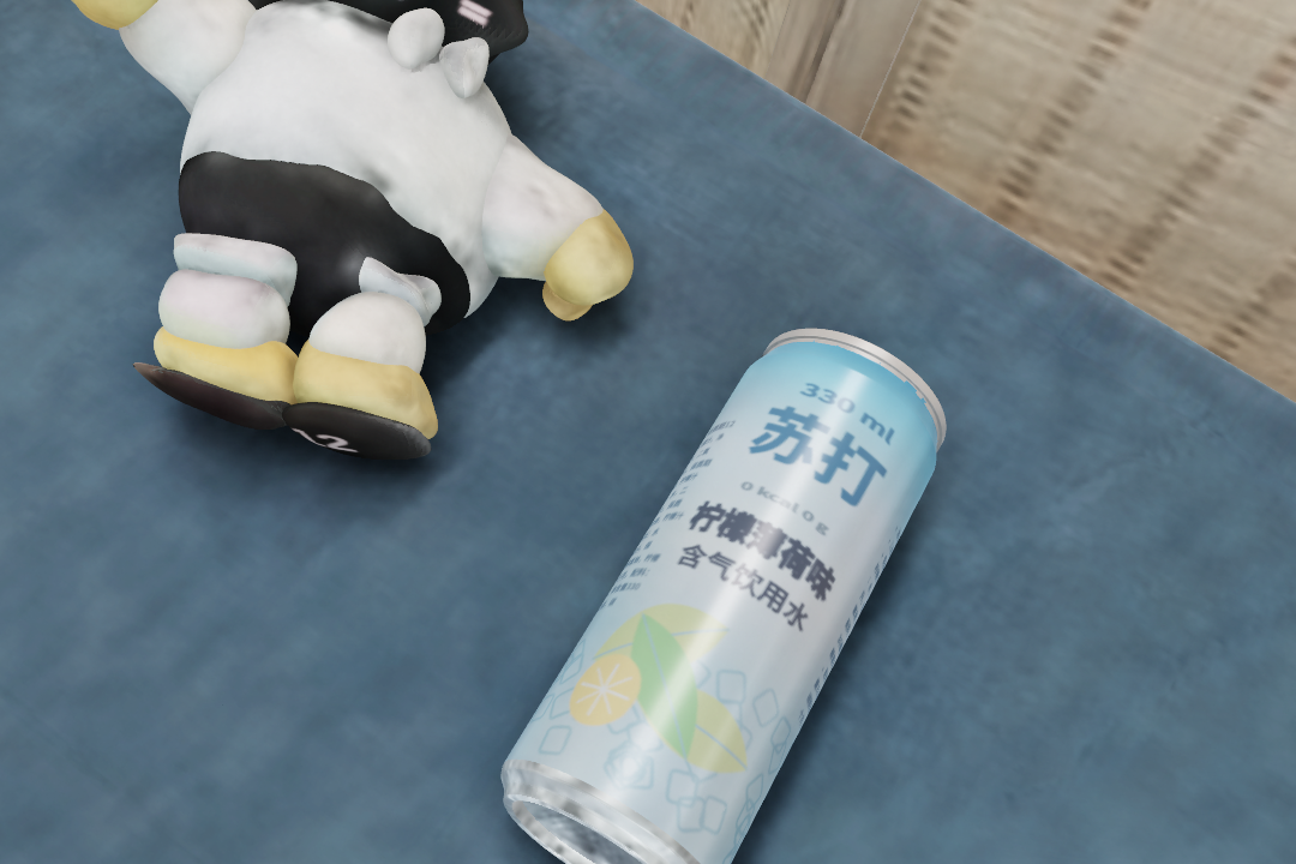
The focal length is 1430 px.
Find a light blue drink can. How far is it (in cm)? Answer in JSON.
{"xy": [696, 613], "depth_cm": 33.1}
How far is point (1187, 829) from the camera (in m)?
0.379
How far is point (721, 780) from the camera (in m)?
0.319
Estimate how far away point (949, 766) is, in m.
0.379
